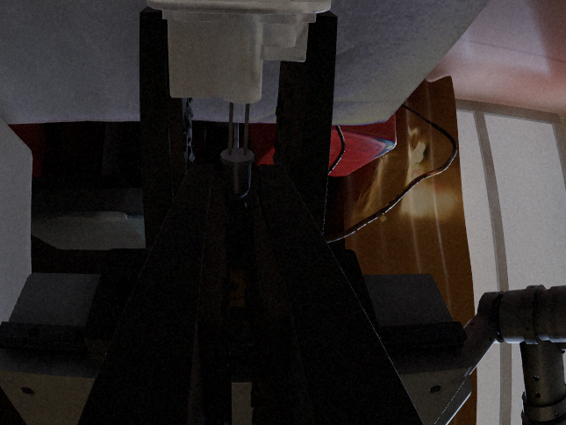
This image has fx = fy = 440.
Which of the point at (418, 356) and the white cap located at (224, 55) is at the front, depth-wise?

the white cap located at (224, 55)

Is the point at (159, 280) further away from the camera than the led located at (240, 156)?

no

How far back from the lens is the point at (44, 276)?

139mm

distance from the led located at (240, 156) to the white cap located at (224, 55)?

18mm

